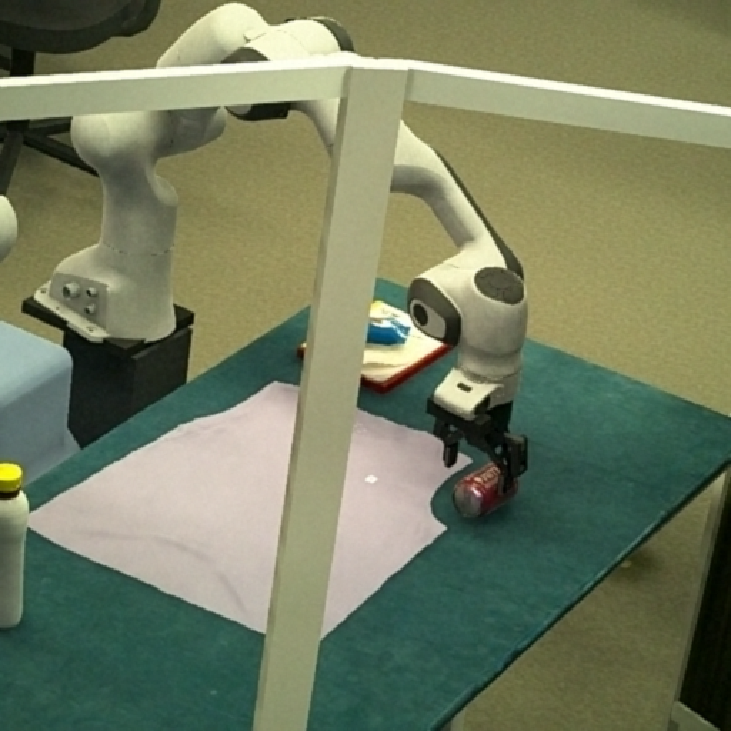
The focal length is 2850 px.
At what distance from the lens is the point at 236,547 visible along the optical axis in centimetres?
385.8

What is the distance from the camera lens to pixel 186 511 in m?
3.92

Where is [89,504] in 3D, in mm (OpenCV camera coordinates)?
(-378, 191, 3902)

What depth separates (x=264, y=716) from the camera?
9.969 feet

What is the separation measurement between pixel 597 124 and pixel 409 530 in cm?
133.7

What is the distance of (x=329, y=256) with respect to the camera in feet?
9.10

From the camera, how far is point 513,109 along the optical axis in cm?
270.5

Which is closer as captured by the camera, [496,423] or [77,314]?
[496,423]

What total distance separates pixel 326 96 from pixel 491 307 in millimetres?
1141

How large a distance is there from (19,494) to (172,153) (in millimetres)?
811

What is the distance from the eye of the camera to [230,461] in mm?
4050

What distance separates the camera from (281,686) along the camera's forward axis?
3.02 meters

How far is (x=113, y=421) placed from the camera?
14.280 ft

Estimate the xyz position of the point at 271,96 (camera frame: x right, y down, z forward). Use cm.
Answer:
(-8.7, -25.1, 265.9)

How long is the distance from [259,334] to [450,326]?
204.8cm

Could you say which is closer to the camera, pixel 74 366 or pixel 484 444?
pixel 484 444

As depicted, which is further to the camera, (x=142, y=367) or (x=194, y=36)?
(x=142, y=367)
